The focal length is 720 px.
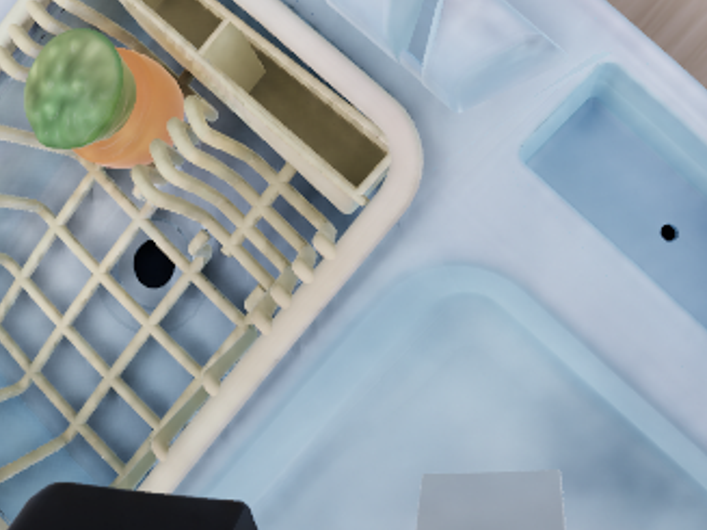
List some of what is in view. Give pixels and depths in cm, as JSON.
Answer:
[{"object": "orange green toy", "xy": [135, 104], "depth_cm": 19.6}, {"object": "yellow dish rack", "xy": [189, 29], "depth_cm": 22.3}]

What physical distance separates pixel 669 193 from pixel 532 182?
57mm

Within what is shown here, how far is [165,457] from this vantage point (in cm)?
18.6

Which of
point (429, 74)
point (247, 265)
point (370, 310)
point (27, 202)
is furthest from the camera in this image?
point (27, 202)

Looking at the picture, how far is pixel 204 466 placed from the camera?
7.55 inches

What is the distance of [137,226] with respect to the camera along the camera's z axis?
24.3 cm

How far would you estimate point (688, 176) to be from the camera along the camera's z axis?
192mm

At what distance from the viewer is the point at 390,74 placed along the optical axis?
0.176 m

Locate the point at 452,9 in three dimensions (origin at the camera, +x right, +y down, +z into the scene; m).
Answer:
(0.021, -0.057, 0.151)

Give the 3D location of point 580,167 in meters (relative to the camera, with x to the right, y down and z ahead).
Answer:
(0.066, -0.029, 0.202)

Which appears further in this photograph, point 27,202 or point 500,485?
point 27,202

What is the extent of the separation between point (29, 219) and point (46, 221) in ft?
0.054

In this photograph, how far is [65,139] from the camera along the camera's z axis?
18.1cm

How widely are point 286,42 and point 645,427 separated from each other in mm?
149

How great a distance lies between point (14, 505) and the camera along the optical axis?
22.1 centimetres

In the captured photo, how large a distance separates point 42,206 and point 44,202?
0.010 meters

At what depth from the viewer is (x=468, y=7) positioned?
0.494ft

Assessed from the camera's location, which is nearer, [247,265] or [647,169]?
[647,169]
